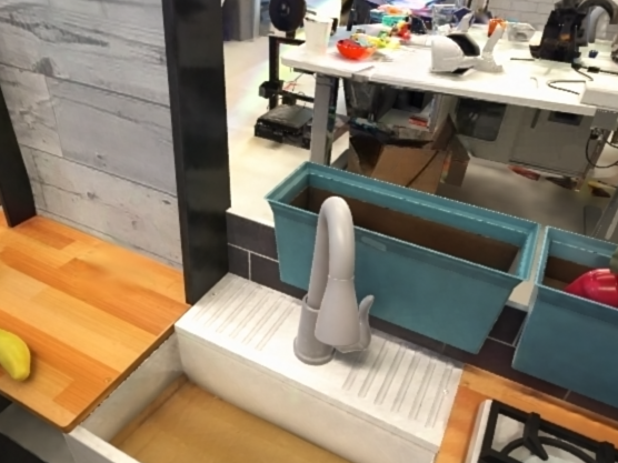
The camera is separated from the yellow banana near column 19, row 360 by 47.2 centimeters.
Comparing how far the surface at column 118, row 68 and the gray faucet near column 336, row 299 are from the camera, the nearer is the gray faucet near column 336, row 299.
The gray faucet near column 336, row 299 and the surface at column 444, row 329 are 17.2 centimeters apart.
Of the red toy vegetables near column 607, row 288 and the surface at column 380, row 225, the more remote from the camera is the surface at column 380, row 225.
From where the picture was taken, the surface at column 444, row 329 is about 48.3 centimeters away.
Checking the surface at column 266, row 353 against the surface at column 507, row 440, the one with less depth is the surface at column 507, row 440.
The range from the camera to the surface at column 165, row 366 is 56.4 centimeters.
From the viewpoint of this photo, the surface at column 320, row 172 is 55.7 centimeters away.
